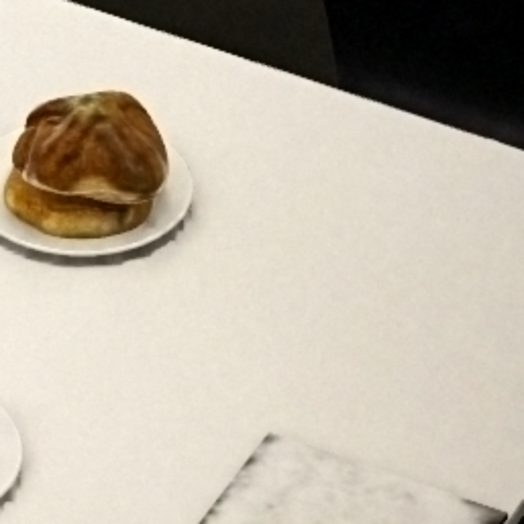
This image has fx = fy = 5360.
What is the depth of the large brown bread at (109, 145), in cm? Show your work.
Real size ~ 12.0 cm
Opposite edges: (24, 131), (166, 155)
Size in the image = sqrt((166 - 24)**2 + (155 - 131)**2) = 144 px
Distance from the camera = focal length * real size / size in the image = 5360 * 12.0 / 144 = 446.7 cm
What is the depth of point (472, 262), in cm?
442.8
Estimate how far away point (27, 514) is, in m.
4.186
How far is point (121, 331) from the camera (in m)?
4.368
